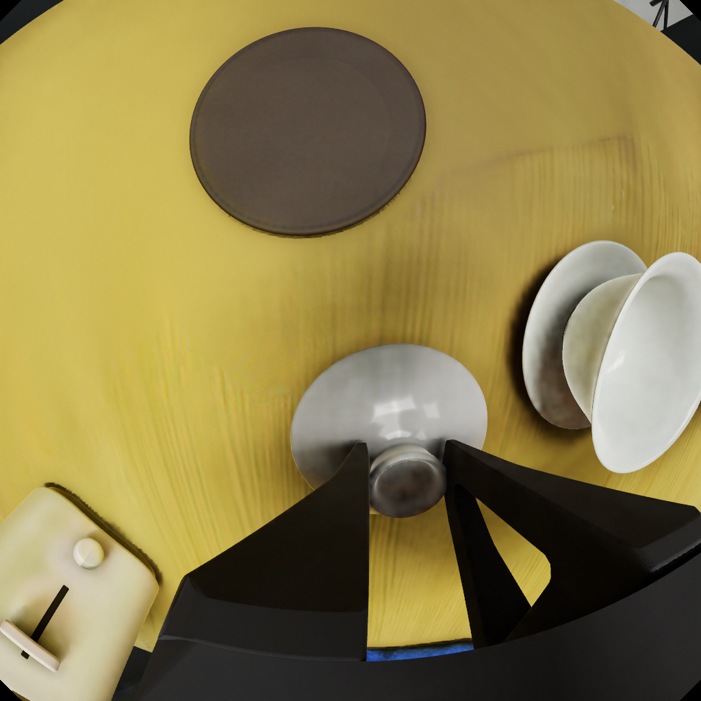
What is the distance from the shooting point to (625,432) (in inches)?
4.13

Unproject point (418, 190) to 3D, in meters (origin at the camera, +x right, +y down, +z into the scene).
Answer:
(0.027, -0.064, 0.121)

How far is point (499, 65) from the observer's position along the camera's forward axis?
101mm

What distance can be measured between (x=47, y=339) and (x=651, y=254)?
1.153 feet

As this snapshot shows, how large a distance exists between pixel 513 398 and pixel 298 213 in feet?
0.426

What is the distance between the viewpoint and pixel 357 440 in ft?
0.332

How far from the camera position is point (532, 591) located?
210 mm

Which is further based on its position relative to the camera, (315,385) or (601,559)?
(315,385)

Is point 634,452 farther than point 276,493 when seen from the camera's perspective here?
No

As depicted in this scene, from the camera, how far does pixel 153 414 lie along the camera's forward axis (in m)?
0.151

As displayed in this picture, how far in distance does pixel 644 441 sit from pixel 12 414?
38.9 centimetres

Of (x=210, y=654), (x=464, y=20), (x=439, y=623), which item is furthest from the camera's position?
(x=439, y=623)

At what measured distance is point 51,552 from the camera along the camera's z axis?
12.3 cm

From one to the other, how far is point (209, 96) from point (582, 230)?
0.179 metres

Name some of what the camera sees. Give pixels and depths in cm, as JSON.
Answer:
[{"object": "white teacup", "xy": [649, 328], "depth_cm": 11.2}, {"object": "dark brown round coaster", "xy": [323, 96], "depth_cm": 10.5}]

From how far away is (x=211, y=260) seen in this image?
129 millimetres

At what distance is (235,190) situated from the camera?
117mm

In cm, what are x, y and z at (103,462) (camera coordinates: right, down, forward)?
(-15.9, 7.2, 16.3)
